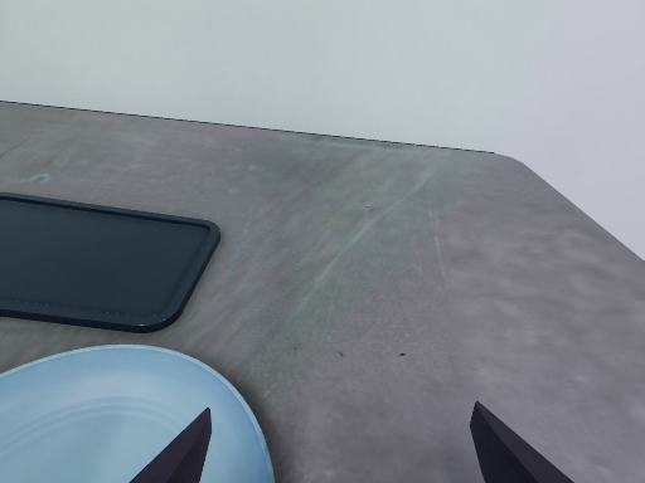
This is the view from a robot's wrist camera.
Of the black tray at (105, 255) and the spot at (184, 379), the one closer to the gripper's fingertips is the spot at (184, 379).
To line the gripper up with the spot at (169, 419), it should move 0.10 m left and 0.08 m down.
The approach-axis offset between the TCP and the spot at (169, 419) is 0.07 m.
